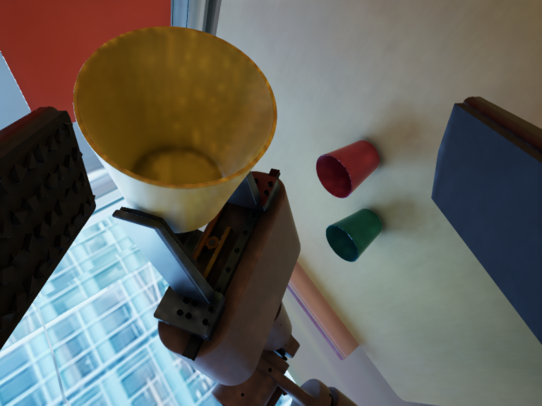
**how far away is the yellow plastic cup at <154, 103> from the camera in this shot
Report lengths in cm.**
18.9 cm

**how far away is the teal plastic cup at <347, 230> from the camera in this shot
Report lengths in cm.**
63.5 cm

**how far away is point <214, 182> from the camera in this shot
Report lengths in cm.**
13.5 cm

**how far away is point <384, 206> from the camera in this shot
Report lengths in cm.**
64.9 cm

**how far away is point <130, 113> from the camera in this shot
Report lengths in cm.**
18.2 cm

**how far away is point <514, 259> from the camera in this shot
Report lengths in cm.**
6.3 cm

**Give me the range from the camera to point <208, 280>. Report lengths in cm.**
25.7 cm

